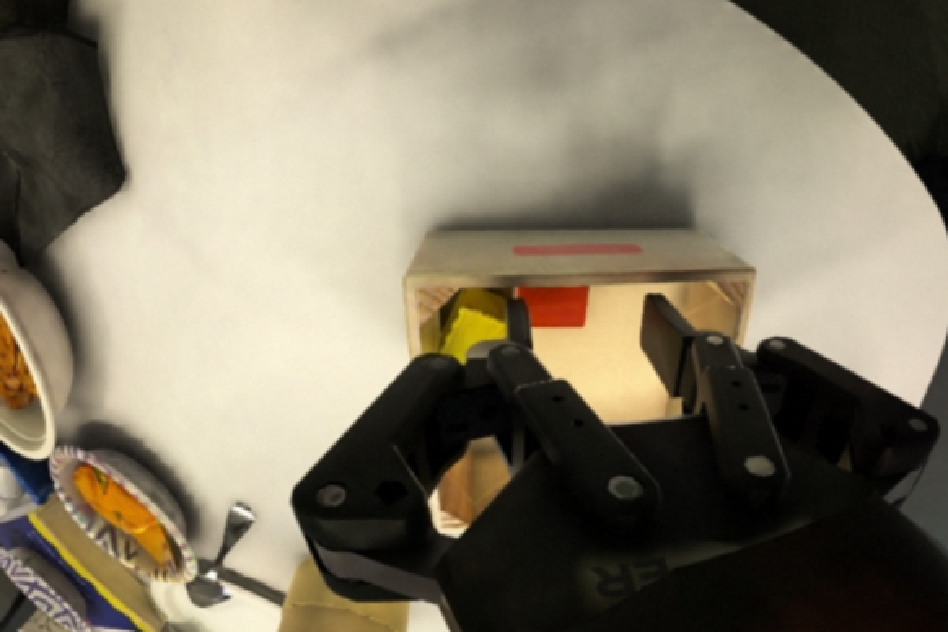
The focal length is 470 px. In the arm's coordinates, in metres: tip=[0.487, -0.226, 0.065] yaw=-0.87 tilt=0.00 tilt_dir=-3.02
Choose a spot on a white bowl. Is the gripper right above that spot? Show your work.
White bowl: pixel (54, 362)
Going straight down, the gripper lands at: (572, 292)
Error right in the picture ~ -0.318 m
Error up in the picture ~ -0.056 m
Picture right, in the arm's axes = (cos(yaw), sin(yaw)) = (cos(-0.87), sin(-0.87)) = (0.645, -0.764)
Picture up, in the arm's axes = (-sin(yaw), cos(yaw)) = (0.764, 0.645)
Move = error right * picture right + error up * picture up = -0.318 * (0.645, -0.764) + (-0.056) * (0.764, 0.645) = (-0.248, 0.207) m
Goal = tip + move = (0.487, -0.226) + (-0.248, 0.207) = (0.239, -0.019) m
Length of the move = sqrt((-0.248)**2 + 0.207**2) = 0.323 m
Lined up (within 0.02 m)? 0.323 >= 0.02, so no
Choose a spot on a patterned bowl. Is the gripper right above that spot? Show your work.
Patterned bowl: pixel (113, 536)
Going straight down, the gripper lands at: (572, 292)
Error right in the picture ~ -0.373 m
Error up in the picture ~ -0.244 m
Picture right, in the arm's axes = (cos(yaw), sin(yaw)) = (cos(-0.87), sin(-0.87)) = (0.645, -0.764)
Picture up, in the arm's axes = (-sin(yaw), cos(yaw)) = (0.764, 0.645)
Move = error right * picture right + error up * picture up = -0.373 * (0.645, -0.764) + (-0.244) * (0.764, 0.645) = (-0.427, 0.128) m
Goal = tip + move = (0.487, -0.226) + (-0.427, 0.128) = (0.060, -0.098) m
Length of the move = sqrt((-0.427)**2 + 0.128**2) = 0.446 m
Lined up (within 0.02 m)? 0.446 >= 0.02, so no
